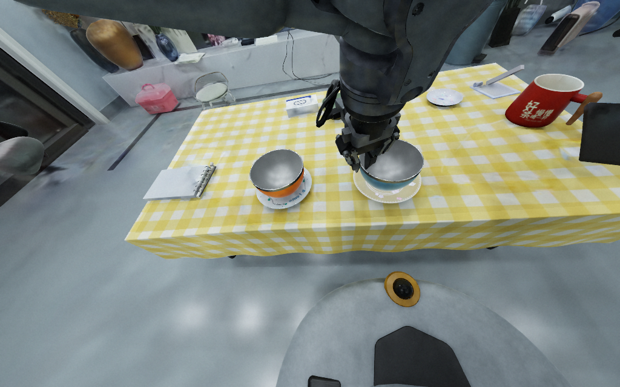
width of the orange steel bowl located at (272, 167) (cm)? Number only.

12.4

